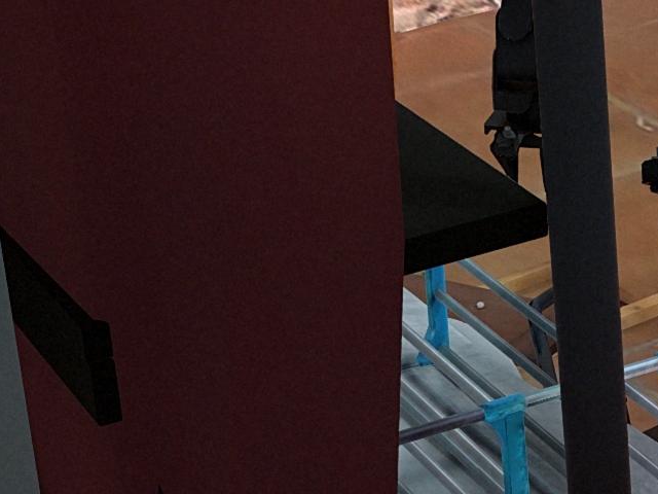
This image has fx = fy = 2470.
**Question:** Could you estimate how far pixel (442, 316) is from the camera (m)? Round it.
**Answer:** roughly 2.9 m

**Question:** What's the camera depth reading for pixel (504, 66) (m)? Round it.
**Answer:** roughly 3.2 m

**Question:** In this picture, how far from the camera is pixel (540, 295) (m)? Round it.
**Answer:** roughly 3.1 m

